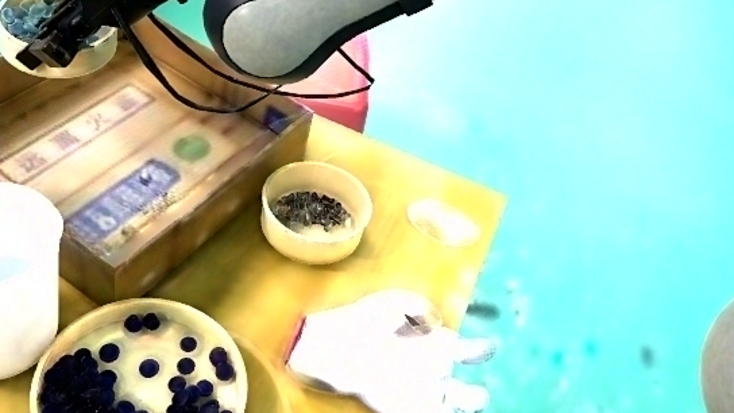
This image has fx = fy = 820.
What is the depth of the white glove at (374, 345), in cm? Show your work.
True size ~ 18.9 cm
Endpoints: (311, 313), (488, 405)
Apparent size = sqrt((488 - 311)**2 + (405 - 313)**2) = 199 px
Distance = focal length * true size / apparent size = 820 * 18.9 / 199 = 77.9 cm
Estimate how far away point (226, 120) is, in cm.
102.7
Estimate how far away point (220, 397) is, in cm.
74.2
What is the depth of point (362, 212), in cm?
92.7
